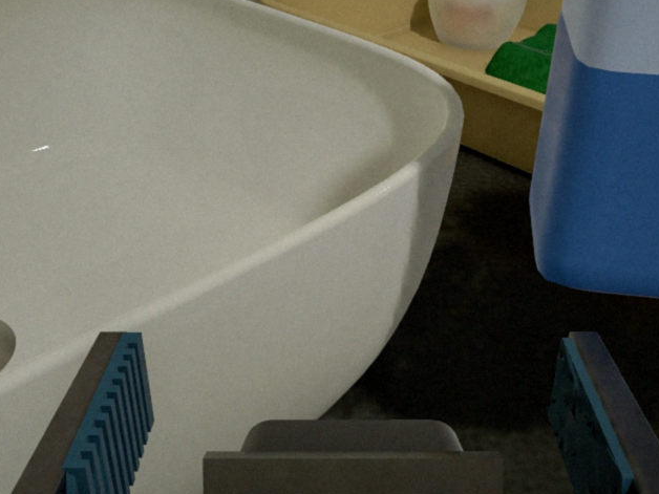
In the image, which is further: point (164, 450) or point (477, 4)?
point (477, 4)

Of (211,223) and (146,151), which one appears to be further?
(146,151)

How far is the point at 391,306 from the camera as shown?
30.9 cm

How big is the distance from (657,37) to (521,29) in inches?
25.42

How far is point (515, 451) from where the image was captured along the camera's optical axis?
336mm

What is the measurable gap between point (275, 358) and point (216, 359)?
0.092 feet

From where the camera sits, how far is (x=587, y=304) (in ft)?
1.390

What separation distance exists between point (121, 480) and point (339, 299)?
0.127 meters

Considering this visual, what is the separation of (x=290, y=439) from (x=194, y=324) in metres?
0.143

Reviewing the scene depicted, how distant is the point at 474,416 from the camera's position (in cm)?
35.3

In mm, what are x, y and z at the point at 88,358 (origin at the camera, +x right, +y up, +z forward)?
(-49, -22, 157)

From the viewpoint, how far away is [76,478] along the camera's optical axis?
13.1 centimetres

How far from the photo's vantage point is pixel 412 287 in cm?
32.5

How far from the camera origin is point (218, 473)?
0.070 m

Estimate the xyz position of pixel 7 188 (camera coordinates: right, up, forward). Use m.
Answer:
(-0.195, 0.036, 0.474)

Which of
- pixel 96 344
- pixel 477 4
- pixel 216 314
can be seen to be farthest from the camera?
pixel 477 4

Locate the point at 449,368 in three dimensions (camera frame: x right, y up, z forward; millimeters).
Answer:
(59, -60, 380)

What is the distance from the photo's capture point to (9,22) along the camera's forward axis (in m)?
0.479

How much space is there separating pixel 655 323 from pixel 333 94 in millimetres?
212

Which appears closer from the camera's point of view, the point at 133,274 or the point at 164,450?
the point at 164,450

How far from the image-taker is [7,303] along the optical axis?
0.393m

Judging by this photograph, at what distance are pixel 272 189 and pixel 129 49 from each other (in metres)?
0.151

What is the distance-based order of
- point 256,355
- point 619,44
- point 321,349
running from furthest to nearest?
point 321,349 > point 256,355 > point 619,44
